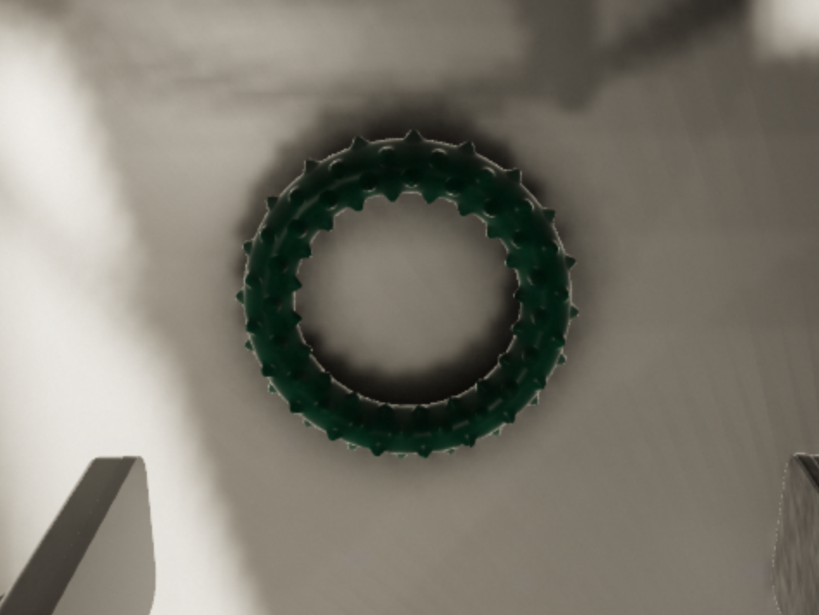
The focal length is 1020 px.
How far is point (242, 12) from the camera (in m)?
0.18
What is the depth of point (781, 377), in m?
0.20
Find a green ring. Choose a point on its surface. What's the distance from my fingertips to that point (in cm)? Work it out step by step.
Where the fingertips would meet: pixel (463, 479), depth ~ 14.0 cm
Green ring: pixel (334, 189), depth ~ 17.7 cm
Ahead = object depth - fingertip depth = 17.7 - 14.0 = 3.7 cm
Right of the fingertips ~ -2.1 cm
Down from the fingertips ~ -4.6 cm
Straight-line distance = sqrt(ahead**2 + right**2 + down**2) = sqrt(3.7**2 + (-2.1)**2 + (-4.6)**2) = 6.3 cm
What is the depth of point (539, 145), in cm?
18.4
